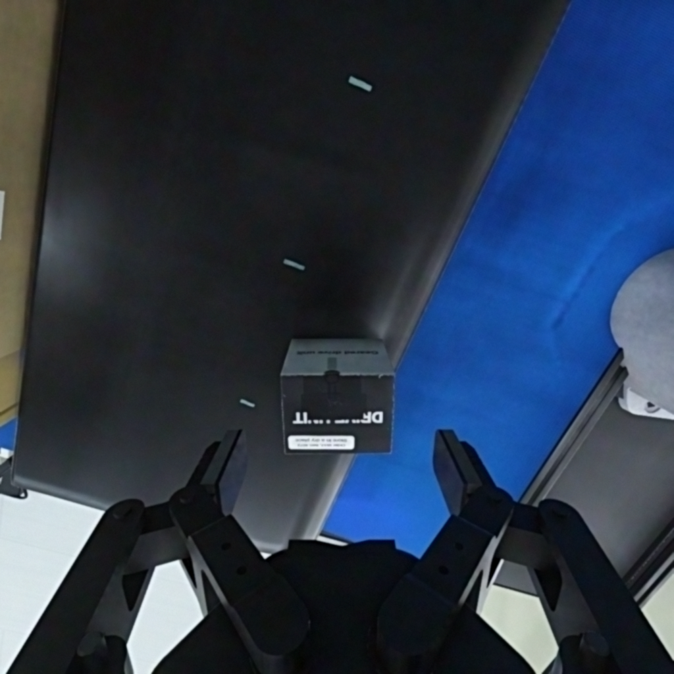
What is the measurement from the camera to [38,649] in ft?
0.26

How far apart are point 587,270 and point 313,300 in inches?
9.15

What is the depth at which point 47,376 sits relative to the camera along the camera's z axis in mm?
238

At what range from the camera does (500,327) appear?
0.31 m

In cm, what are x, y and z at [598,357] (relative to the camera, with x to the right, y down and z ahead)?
(22.3, 1.7, 31.1)

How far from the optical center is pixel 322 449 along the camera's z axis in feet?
0.64

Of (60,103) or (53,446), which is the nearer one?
(60,103)

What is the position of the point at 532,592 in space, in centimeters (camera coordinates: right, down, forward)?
(22.4, 29.3, 41.9)

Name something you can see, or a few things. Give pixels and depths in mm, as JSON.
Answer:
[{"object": "black box", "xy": [357, 417], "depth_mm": 188}]

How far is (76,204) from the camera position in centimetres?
20.4

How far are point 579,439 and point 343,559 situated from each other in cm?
31.5

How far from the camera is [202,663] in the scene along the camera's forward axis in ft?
0.25

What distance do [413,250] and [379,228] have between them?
24 mm

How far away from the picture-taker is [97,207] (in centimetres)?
20.5

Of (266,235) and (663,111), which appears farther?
(663,111)

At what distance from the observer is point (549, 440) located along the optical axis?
33.5 centimetres

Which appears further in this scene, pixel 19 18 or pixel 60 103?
pixel 60 103

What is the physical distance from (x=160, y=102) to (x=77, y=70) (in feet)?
0.14
